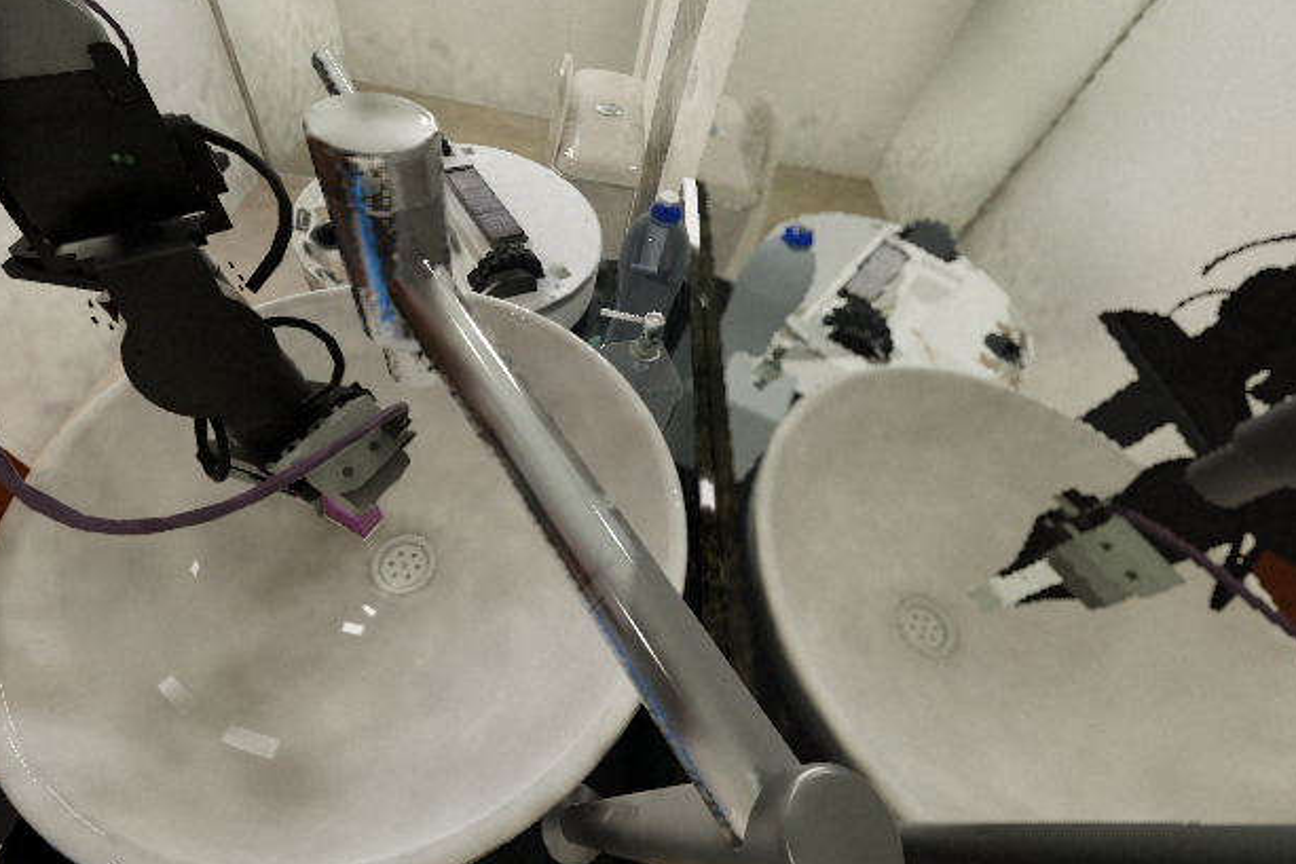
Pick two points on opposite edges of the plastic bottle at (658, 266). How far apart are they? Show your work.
True size ≈ 6.4 cm
Edges: (617, 258), (686, 272)
Size in the image = √((686 - 617)² + (272 - 258)²) = 70 px
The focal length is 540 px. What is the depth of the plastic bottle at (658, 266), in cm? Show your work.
Distance = focal length × true size / size in the image = 540 × 6.4 / 70 = 49.4 cm
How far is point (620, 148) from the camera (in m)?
1.014
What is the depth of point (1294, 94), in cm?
10.3
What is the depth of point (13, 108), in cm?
22.3
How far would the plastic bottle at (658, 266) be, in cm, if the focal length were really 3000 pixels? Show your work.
Distance = focal length × true size / size in the image = 3000 × 6.4 / 70 = 274.3 cm
